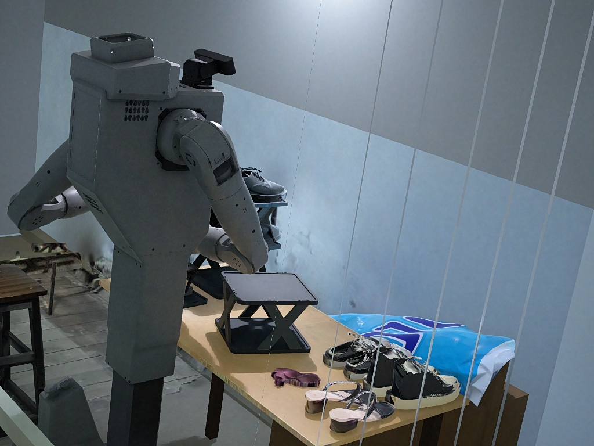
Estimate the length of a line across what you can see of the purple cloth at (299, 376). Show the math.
Actual size ≈ 13.9 cm
Edges: (272, 376), (318, 377)
Size in the image = √((318 - 272)² + (377 - 376)²) = 46 px
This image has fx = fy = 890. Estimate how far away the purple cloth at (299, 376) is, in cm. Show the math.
Distance from the camera = focal length × actual size / size in the image = 890 × 13.9 / 46 = 268.9 cm
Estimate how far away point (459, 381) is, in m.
2.692
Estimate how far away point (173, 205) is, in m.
2.529
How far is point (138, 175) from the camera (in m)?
2.424
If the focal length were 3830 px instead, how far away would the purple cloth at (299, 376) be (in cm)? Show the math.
Distance from the camera = focal length × actual size / size in the image = 3830 × 13.9 / 46 = 1157.3 cm
